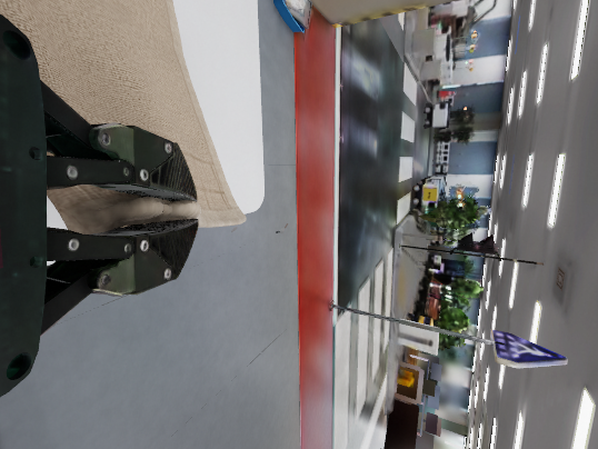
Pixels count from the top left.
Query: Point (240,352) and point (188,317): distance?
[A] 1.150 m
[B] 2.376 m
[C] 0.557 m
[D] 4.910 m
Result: C
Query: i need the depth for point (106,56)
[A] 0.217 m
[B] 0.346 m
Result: A
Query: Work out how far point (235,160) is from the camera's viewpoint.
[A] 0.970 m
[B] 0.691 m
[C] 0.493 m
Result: C
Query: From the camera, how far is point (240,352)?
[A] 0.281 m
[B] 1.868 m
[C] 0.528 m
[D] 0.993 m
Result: B
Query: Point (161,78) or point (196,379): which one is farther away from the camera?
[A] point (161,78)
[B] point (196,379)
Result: B
